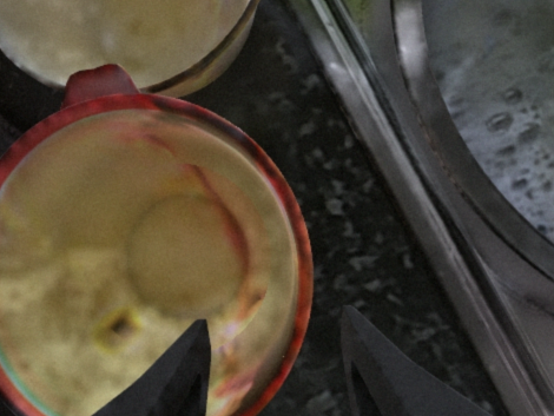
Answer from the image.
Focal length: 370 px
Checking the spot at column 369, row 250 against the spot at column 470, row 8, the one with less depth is the spot at column 369, row 250.
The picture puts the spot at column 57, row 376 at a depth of 5.6 inches.
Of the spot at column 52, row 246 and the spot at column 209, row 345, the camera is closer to the spot at column 209, row 345.
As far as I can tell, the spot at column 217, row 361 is 6.4 inches from the camera.
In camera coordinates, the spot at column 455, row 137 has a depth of 6.8 inches.
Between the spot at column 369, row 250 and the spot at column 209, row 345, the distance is 4.1 inches.
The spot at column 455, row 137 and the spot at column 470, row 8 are 4.2 inches apart.
